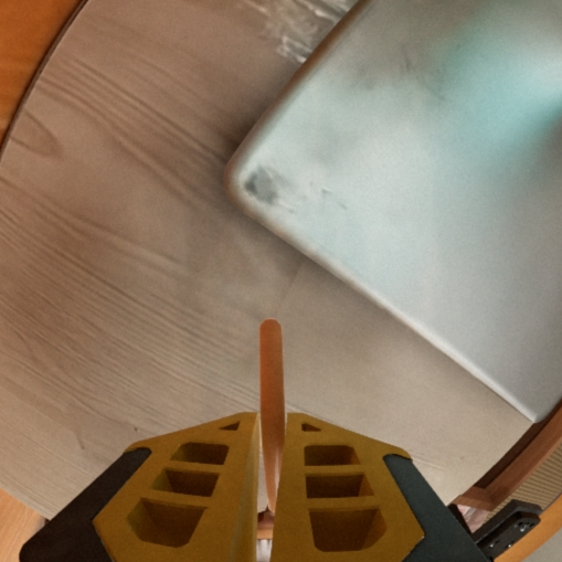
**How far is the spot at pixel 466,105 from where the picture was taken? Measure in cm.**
about 10.7 centimeters

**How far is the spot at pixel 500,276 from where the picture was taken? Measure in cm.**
about 12.9 centimeters

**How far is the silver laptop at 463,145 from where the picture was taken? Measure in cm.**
about 11.2 centimeters

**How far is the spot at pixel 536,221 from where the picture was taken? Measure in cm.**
about 12.3 centimeters

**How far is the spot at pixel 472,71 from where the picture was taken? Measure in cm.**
about 10.3 centimeters

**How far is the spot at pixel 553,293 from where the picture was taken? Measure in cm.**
about 13.4 centimeters

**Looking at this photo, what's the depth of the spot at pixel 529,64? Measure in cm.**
about 10.1 centimeters

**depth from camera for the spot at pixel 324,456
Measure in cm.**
about 6.7 centimeters

